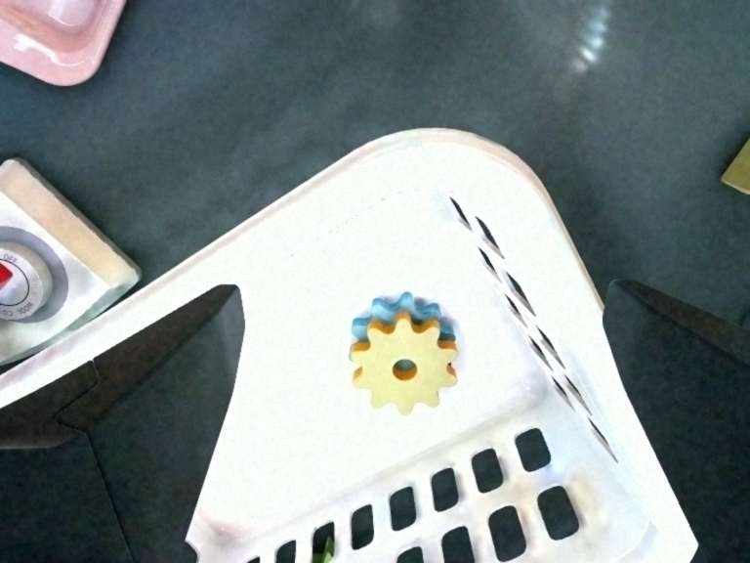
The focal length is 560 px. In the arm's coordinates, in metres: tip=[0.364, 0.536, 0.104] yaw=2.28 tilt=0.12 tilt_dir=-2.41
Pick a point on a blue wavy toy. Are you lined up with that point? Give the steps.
Blue wavy toy: pixel (359, 325)
Spot straight below the gripper: (400, 175)
Error right in the image ≈ -0.020 m
Error up in the image ≈ -0.078 m
Image right, in the arm's axes = (cos(yaw), sin(yaw)) = (cos(2.28), sin(2.28)) = (-0.651, 0.759)
Image up, in the arm's axes = (-sin(yaw), cos(yaw)) = (-0.759, -0.651)
Move = error right × image right + error up × image up = -0.020 × (-0.651, 0.759) + (-0.078) × (-0.759, -0.651) = (0.072, 0.036) m
Target = tip + move = (0.364, 0.536) + (0.072, 0.036) = (0.436, 0.572) m
Length of the move = √(0.072² + 0.036²) = 0.080 m
Lined up (within 0.02 m)? 0.080 ≥ 0.02, so no
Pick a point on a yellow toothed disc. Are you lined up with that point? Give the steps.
Yellow toothed disc: pixel (418, 341)
Spot straight below the gripper: (400, 175)
Error right in the image ≈ 0.008 m
Error up in the image ≈ -0.082 m
Image right, in the arm's axes = (cos(yaw), sin(yaw)) = (cos(2.28), sin(2.28)) = (-0.651, 0.759)
Image up, in the arm's axes = (-sin(yaw), cos(yaw)) = (-0.759, -0.651)
Move = error right × image right + error up × image up = 0.008 × (-0.651, 0.759) + (-0.082) × (-0.759, -0.651) = (0.057, 0.059) m
Target = tip + move = (0.364, 0.536) + (0.057, 0.059) = (0.421, 0.595) m
Length of the move = √(0.057² + 0.059²) = 0.082 m
Lined up (within 0.02 m)? 0.082 ≥ 0.02, so no
